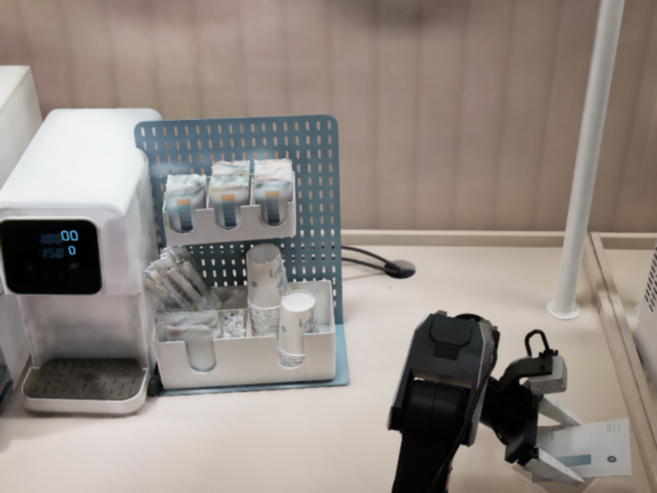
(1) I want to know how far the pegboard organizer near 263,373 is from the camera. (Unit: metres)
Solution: 1.45 metres
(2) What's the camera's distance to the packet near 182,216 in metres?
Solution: 1.32 metres
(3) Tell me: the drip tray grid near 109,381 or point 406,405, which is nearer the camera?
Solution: point 406,405
